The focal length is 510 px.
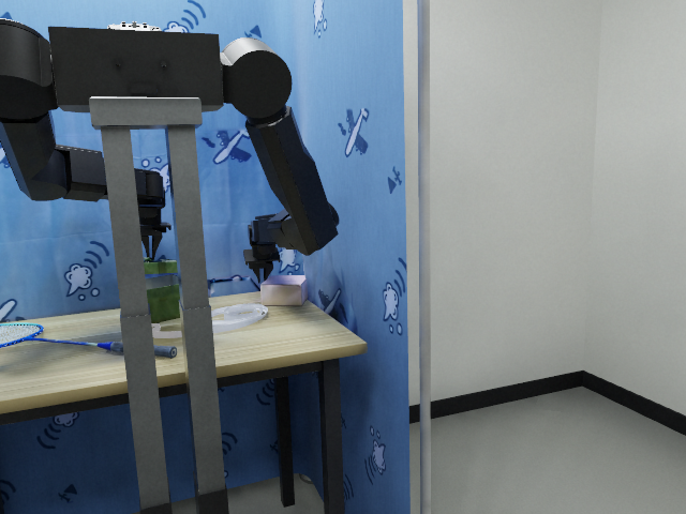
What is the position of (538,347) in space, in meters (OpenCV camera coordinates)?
(0.933, 0.433, 2.486)

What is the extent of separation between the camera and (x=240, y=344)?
116.1cm

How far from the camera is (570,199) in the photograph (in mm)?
2419

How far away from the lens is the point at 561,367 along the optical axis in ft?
8.396

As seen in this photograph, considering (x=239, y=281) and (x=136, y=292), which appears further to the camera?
(x=239, y=281)

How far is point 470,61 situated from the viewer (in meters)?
2.116

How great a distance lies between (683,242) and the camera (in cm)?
208.2

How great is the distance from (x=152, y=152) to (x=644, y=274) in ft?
6.711

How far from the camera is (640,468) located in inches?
75.63

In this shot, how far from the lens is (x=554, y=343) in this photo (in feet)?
8.265

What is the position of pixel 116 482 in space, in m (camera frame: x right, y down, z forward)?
(-0.716, 0.712, 1.570)

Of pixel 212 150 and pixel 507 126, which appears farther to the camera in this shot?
pixel 507 126

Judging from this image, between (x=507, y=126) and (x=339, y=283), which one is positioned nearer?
(x=339, y=283)

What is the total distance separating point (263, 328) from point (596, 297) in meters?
1.866

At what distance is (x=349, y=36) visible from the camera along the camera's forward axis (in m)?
1.134

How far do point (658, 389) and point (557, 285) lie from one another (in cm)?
58.6

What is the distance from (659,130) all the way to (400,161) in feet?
5.471

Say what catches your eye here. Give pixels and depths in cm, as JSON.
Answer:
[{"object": "pink box", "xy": [273, 287], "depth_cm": 146.2}, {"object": "long white strip", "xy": [232, 318], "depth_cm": 133.4}, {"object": "blue badminton racket", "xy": [118, 348], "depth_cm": 110.9}]
